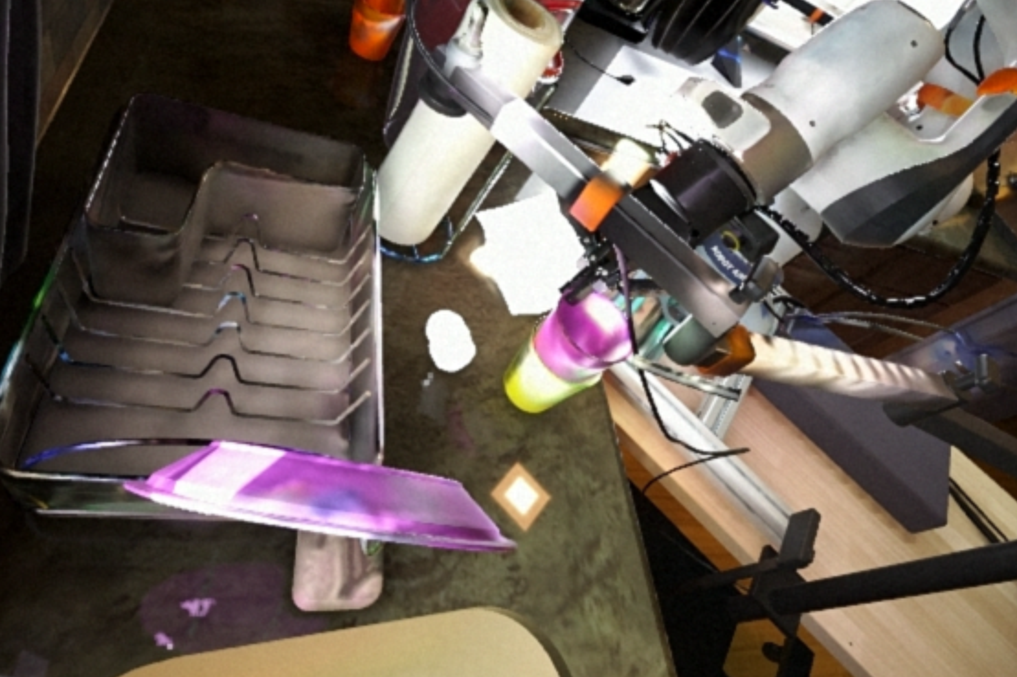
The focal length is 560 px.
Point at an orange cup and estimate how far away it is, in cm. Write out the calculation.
Position in the image: (380, 17)
Edges: (352, 18), (401, 25)
Span in the image = sqrt((401 - 352)**2 + (25 - 18)**2) = 49 px
True span ~ 7.1 cm
Depth = focal length * true span / span in the image = 560 * 7.1 / 49 = 81.1 cm
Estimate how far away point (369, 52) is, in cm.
84.3
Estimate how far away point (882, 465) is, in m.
0.885
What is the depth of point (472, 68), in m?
0.336
